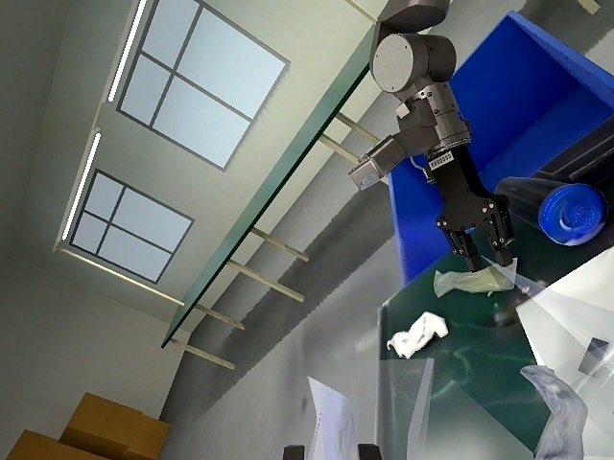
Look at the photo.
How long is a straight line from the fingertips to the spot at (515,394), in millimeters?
430
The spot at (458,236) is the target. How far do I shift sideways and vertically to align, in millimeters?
172 right; 1 up
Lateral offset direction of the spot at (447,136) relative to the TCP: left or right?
right
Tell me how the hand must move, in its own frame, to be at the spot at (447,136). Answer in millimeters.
147 right; 123 up; 353 forward
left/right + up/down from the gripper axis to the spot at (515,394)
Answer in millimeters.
240 right; 185 down
